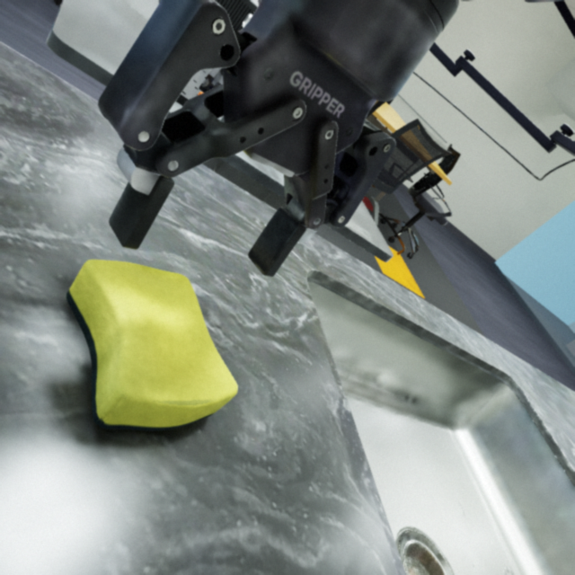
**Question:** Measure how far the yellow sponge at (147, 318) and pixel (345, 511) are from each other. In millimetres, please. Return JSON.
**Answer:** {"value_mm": 181}

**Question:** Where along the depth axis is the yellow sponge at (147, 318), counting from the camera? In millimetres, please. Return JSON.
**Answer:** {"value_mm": 255}

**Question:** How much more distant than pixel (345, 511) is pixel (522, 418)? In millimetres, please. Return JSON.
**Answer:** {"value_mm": 491}

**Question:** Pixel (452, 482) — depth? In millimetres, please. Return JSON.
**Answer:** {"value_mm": 737}

